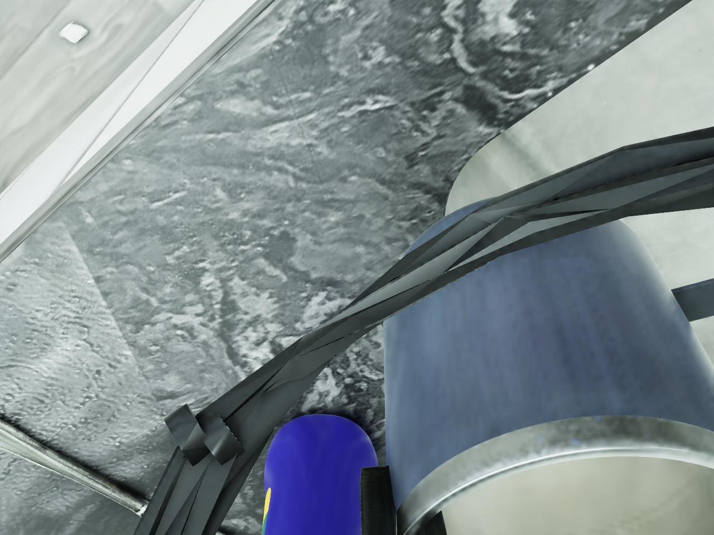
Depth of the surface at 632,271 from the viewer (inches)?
7.0 in or so.
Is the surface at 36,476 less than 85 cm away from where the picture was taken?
Yes
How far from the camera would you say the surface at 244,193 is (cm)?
About 26.2 cm from the camera.
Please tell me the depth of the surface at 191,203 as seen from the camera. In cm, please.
Somewhere near 26.5 cm.
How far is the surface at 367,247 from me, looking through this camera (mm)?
The surface at 367,247 sits about 275 mm away.
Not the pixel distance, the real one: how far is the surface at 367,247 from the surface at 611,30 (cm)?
11.8 cm or so.
